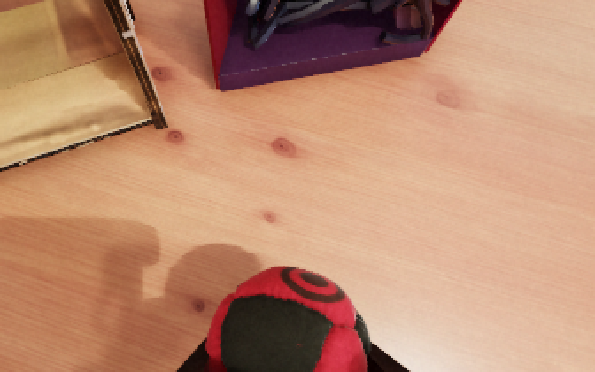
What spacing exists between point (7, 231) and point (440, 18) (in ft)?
1.018

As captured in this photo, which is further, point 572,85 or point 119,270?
point 572,85

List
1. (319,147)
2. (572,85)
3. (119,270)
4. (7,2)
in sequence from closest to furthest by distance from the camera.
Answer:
1. (7,2)
2. (119,270)
3. (319,147)
4. (572,85)

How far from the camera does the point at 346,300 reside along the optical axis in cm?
12.1

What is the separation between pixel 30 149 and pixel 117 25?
11.0 cm

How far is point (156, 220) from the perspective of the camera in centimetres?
20.1

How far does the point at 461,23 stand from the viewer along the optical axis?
292 millimetres

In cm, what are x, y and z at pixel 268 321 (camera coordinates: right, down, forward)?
(-1.2, 4.6, 10.5)

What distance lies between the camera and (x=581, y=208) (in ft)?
0.814

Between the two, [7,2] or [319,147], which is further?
[319,147]

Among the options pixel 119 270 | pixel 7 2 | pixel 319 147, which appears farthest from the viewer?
pixel 319 147

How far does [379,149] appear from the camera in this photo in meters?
0.243

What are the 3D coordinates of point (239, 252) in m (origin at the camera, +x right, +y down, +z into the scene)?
(-0.040, 0.044, 0.202)

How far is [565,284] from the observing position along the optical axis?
0.227m

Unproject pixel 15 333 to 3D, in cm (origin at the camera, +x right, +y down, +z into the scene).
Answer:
(-16.8, 8.8, 16.2)

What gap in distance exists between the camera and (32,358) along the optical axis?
0.159m

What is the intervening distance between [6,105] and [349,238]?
9.11 inches

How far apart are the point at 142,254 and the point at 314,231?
10.9cm

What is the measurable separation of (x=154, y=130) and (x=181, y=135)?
0.019 meters

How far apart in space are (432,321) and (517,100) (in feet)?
0.551

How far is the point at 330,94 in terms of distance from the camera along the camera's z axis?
0.832 ft

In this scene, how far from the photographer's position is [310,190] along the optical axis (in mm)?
225
